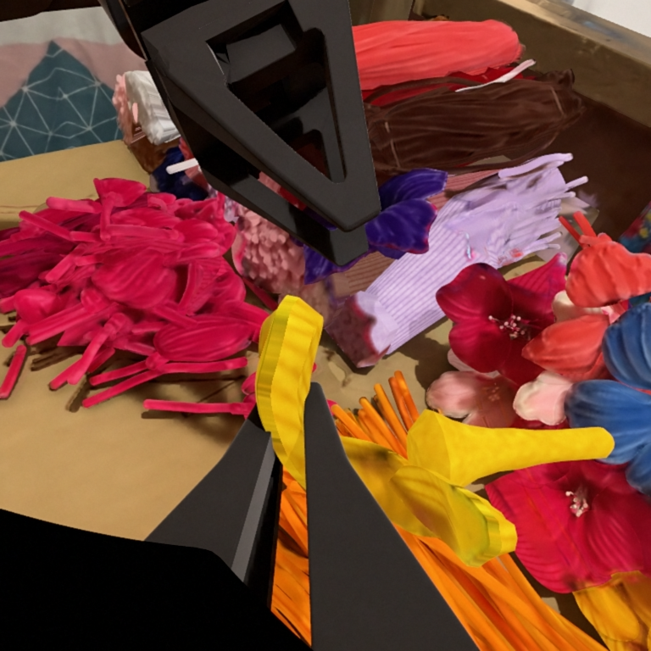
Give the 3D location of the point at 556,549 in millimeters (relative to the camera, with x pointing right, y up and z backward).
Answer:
(145, -141, -331)

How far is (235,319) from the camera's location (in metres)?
0.41

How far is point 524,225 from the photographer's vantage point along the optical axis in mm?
539

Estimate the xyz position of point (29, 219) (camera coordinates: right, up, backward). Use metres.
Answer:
(-0.206, 0.074, -0.367)

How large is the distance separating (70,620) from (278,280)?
43.7cm

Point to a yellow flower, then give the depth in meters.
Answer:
(466, 457), 0.159 meters

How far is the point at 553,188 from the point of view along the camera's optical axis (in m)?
0.54

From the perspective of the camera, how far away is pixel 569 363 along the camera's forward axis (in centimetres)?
31.6

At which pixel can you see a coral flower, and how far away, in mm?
(608, 279), 284 mm

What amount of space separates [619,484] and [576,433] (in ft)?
0.60

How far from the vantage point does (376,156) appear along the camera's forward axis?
14.57 inches

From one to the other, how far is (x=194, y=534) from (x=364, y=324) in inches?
13.94

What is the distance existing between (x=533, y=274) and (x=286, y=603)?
0.996ft

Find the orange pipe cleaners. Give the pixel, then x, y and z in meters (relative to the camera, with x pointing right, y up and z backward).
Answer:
(394, 421), at (0.046, -0.065, -0.355)

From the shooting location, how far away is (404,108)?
372mm

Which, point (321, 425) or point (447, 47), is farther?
point (447, 47)

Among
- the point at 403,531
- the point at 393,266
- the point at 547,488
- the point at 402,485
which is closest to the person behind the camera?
the point at 402,485

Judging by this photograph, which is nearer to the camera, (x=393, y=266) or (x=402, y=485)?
(x=402, y=485)

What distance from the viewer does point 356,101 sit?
175mm

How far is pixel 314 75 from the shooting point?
0.725 ft
